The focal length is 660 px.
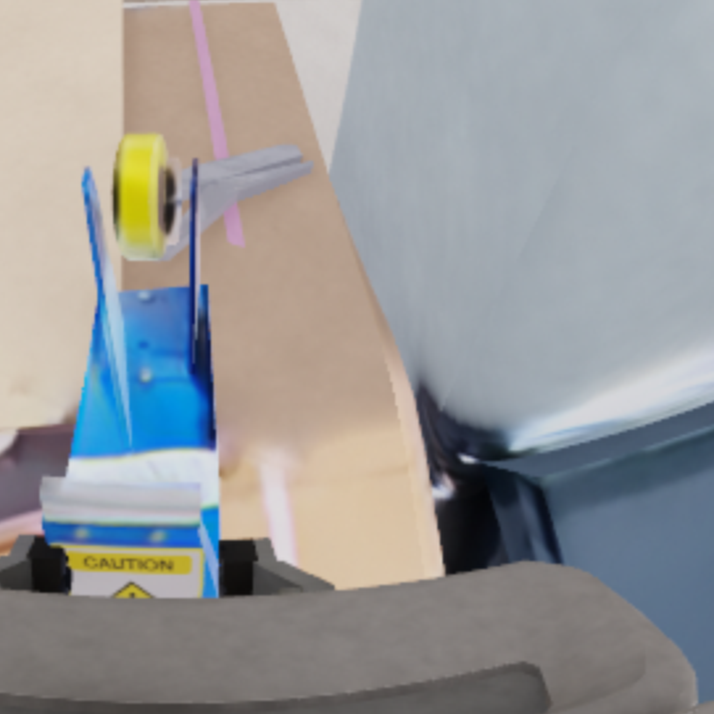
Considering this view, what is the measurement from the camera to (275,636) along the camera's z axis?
0.124 metres

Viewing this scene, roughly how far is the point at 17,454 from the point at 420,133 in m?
0.323

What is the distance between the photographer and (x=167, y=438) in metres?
0.259

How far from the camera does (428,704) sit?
108mm

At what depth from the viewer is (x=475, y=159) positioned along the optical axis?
1.170 ft

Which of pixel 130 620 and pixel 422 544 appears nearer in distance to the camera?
pixel 130 620

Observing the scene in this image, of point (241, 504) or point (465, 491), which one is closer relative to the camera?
point (241, 504)

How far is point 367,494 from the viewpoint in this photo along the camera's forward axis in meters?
0.381

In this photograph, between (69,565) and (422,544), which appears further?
(422,544)

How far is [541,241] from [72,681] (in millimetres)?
266

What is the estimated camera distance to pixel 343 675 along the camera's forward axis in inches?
4.44

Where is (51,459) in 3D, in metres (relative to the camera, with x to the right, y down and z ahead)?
(-0.163, 0.063, 0.340)

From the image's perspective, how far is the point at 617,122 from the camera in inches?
9.85

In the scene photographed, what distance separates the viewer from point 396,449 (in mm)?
400

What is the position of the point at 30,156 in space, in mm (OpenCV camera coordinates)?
(-242, -145, 434)

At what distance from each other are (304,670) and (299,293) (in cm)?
34.7

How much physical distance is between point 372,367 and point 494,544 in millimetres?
145
